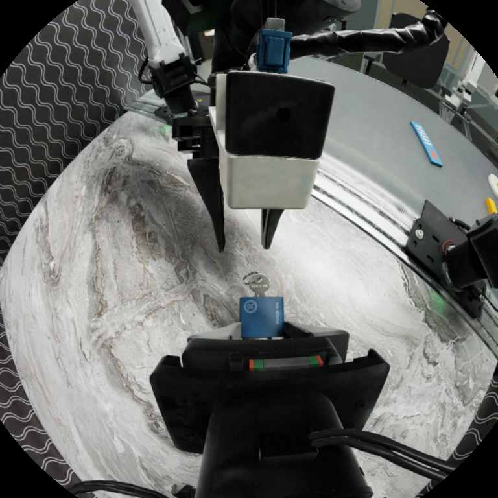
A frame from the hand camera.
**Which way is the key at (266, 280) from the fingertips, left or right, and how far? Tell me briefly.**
Estimate: 4 millimetres right.

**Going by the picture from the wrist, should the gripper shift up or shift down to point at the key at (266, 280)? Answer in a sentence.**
Camera frame says up.

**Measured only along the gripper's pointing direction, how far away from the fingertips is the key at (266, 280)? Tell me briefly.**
16 millimetres.

